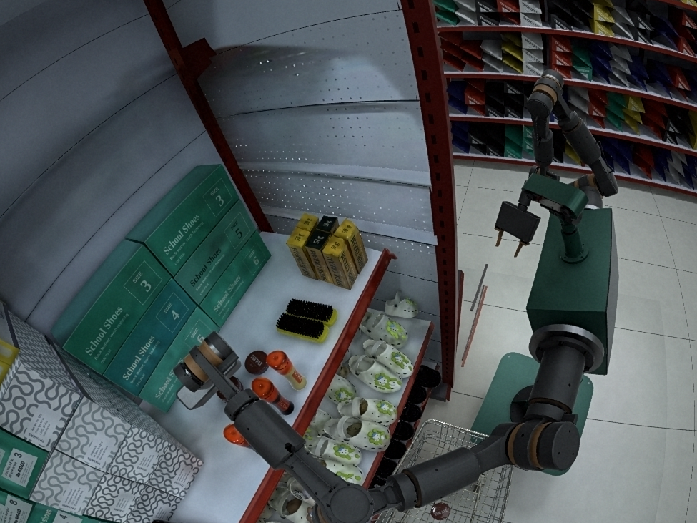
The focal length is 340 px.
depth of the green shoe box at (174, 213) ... 0.730 metres
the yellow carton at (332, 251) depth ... 0.813 metres
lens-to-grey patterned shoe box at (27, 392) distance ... 0.307 metres
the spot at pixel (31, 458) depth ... 0.294 metres
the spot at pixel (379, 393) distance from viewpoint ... 1.038 metres
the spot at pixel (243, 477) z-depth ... 0.610 metres
